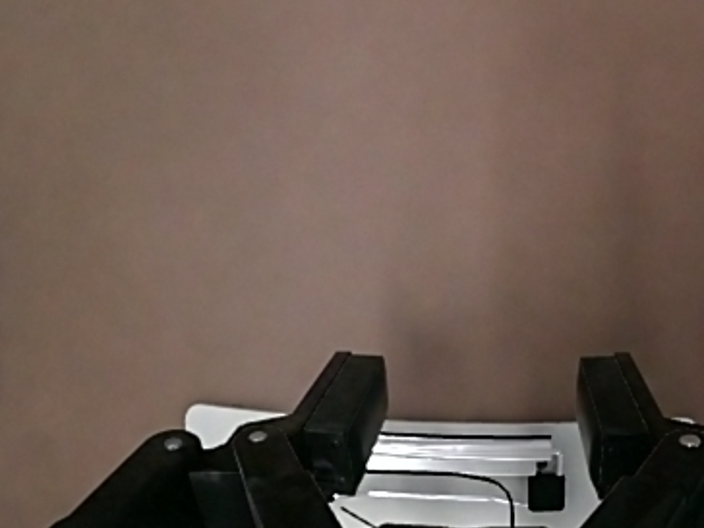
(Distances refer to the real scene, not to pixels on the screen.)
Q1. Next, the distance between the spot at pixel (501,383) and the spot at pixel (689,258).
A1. 91 mm.

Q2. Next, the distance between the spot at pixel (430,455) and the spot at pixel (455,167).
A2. 113 mm.

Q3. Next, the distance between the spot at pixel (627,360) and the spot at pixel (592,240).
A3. 70 mm.

